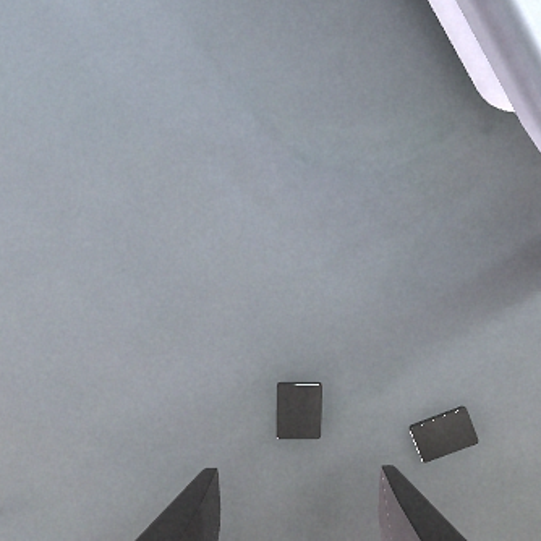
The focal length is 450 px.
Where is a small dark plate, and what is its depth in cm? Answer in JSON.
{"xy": [308, 407], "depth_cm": 13.4}
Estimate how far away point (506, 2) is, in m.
0.055
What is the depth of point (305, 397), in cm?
13.3
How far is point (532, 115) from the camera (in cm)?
6.1
